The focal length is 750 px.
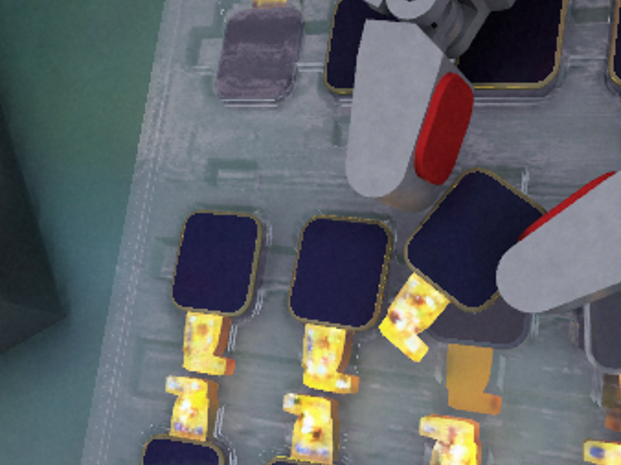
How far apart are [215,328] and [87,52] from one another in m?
0.15

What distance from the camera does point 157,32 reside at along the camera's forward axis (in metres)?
0.34

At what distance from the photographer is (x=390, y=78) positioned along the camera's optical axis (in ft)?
0.72

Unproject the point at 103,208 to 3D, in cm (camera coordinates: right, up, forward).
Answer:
(-9.0, 1.0, 32.6)

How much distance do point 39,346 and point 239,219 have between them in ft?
0.37

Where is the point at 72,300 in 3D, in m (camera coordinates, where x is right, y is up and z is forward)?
(-0.103, -0.030, 0.320)

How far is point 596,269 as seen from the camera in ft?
0.62

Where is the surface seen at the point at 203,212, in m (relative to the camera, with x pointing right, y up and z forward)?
(-0.042, 0.007, 0.291)

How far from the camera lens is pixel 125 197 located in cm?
32.3

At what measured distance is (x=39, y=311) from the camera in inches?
11.79

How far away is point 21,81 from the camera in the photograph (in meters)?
0.36

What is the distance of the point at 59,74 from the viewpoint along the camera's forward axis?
1.161 ft

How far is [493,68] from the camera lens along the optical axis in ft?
0.86

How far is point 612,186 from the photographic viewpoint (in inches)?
7.45
